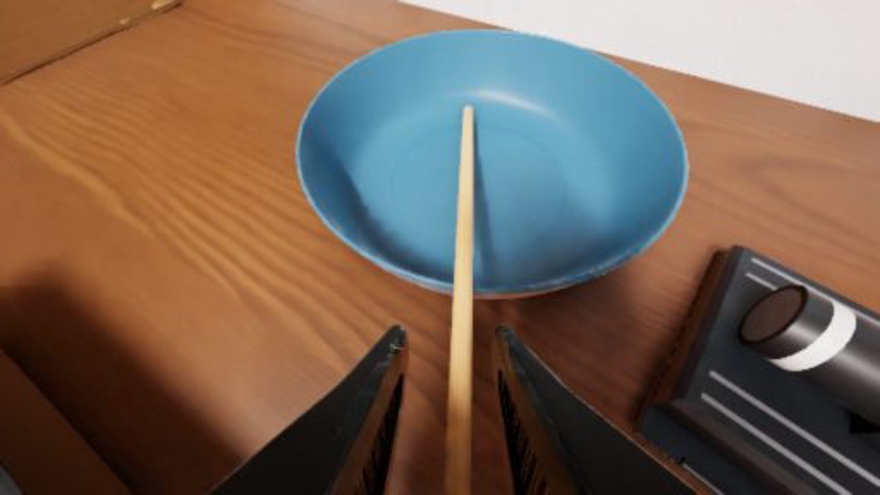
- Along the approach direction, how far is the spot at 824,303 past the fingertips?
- 0.019 meters
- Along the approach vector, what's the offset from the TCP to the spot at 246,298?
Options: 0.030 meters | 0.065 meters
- 0.065 meters
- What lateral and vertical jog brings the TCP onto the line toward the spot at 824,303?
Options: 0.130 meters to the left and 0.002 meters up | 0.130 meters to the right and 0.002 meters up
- 0.130 meters to the right and 0.002 meters up
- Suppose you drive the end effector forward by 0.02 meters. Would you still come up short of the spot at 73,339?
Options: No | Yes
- Yes
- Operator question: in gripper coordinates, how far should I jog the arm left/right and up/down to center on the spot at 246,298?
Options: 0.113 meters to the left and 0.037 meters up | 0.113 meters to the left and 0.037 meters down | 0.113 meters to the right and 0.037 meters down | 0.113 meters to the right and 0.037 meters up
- 0.113 meters to the left and 0.037 meters down
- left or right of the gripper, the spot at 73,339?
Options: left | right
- left
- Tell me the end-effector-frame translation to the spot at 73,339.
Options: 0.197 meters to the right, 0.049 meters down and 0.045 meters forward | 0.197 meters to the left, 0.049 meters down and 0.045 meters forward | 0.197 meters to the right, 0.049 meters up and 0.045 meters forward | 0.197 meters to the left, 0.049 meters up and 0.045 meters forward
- 0.197 meters to the left, 0.049 meters down and 0.045 meters forward
